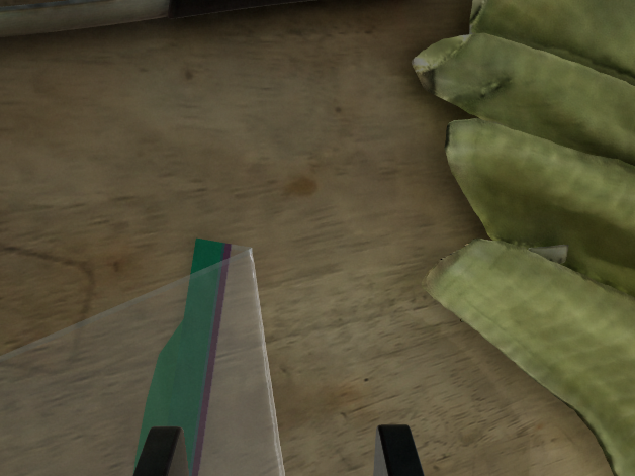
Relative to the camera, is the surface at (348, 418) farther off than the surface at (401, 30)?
No.
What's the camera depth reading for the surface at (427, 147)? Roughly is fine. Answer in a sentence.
The camera sees the surface at (427, 147) at a depth of 26 cm.
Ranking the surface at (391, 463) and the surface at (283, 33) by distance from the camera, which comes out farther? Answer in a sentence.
Between the surface at (391, 463) and the surface at (283, 33), the greater distance from the camera belongs to the surface at (283, 33).
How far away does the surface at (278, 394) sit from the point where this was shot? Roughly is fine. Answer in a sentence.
The z-distance from the camera to the surface at (278, 394) is 22 cm.
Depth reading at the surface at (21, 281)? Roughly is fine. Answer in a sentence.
The z-distance from the camera to the surface at (21, 281) is 20 cm.
